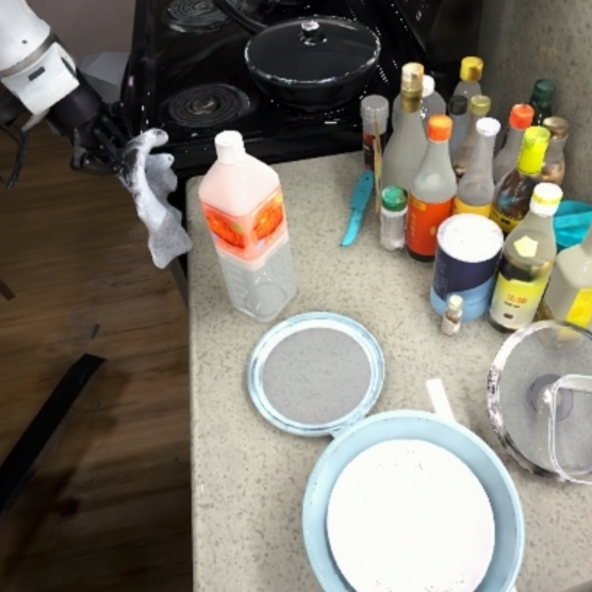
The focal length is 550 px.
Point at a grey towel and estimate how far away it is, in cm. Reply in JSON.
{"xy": [144, 195], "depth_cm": 76.7}
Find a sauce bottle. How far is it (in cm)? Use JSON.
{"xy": [512, 303], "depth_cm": 74.1}
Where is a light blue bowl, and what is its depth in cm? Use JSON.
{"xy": [482, 457], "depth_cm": 59.9}
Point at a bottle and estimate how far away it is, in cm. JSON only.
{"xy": [578, 282], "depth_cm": 65.8}
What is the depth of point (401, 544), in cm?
61.1
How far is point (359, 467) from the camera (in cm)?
63.0
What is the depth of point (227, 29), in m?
1.339
